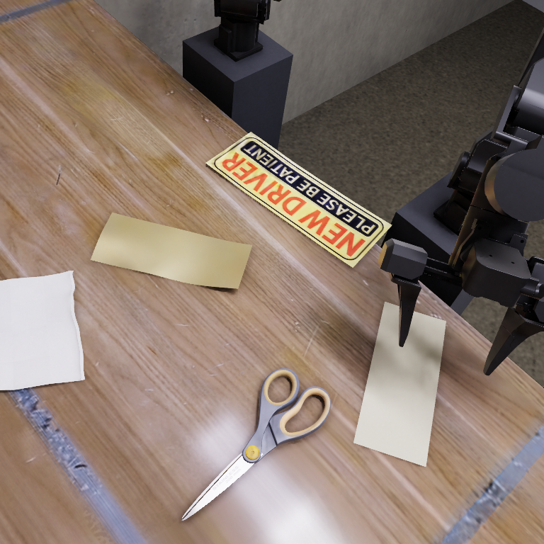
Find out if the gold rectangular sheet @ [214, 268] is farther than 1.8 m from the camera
no
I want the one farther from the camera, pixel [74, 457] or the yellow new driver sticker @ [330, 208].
the yellow new driver sticker @ [330, 208]
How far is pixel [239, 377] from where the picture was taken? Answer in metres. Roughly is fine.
0.66 m
